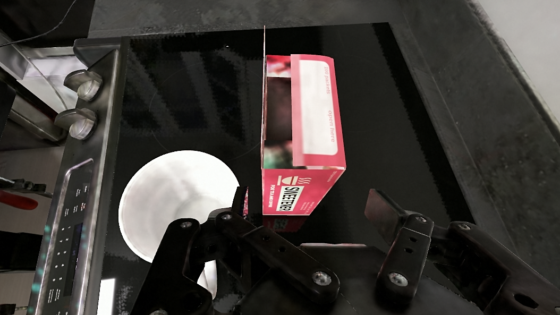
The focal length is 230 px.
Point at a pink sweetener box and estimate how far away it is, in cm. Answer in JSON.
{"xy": [302, 143], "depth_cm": 18.6}
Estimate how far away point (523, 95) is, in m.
0.292
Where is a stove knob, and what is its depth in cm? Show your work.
Pixel: (84, 82)
Endpoints: (75, 92), (91, 71)
Size in the image = sqrt((91 - 75)^2 + (92 - 71)^2) = 26 px
Physical size: about 4.7 cm
Distance from the camera = focal length * physical size / size in the image = 230 * 4.7 / 26 = 41.6 cm
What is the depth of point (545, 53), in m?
0.286
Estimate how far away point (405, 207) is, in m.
0.331
